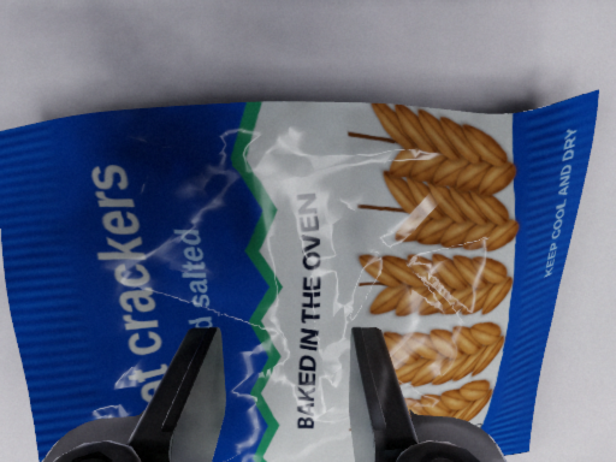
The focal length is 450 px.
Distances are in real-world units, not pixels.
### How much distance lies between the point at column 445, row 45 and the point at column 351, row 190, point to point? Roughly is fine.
That's roughly 0.06m.

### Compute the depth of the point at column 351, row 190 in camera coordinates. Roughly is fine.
Its depth is about 0.14m.

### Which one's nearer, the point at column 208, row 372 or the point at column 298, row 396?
Closer: the point at column 208, row 372

